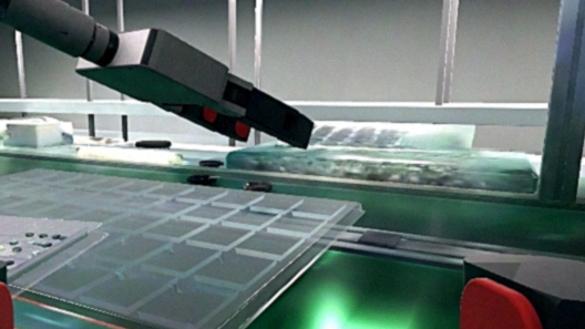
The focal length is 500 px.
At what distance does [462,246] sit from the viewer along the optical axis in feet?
1.68

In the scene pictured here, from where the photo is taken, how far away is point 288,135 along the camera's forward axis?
26.57 inches

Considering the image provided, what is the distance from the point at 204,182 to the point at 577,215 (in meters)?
0.50

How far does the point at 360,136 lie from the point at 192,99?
0.48 metres

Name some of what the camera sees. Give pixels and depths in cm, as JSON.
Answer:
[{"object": "white carton", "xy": [13, 136], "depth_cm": 123.5}]

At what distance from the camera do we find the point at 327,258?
469 mm

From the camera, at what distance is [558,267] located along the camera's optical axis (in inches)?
4.51

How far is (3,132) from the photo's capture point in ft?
4.03

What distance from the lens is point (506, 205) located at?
71.5cm

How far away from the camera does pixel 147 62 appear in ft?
1.64

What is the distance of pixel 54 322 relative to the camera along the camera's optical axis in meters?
0.29

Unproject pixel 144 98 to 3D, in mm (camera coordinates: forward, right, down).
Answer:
(652, -201, -89)

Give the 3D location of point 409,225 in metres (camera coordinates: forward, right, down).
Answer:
(0.596, 0.128, 0.071)
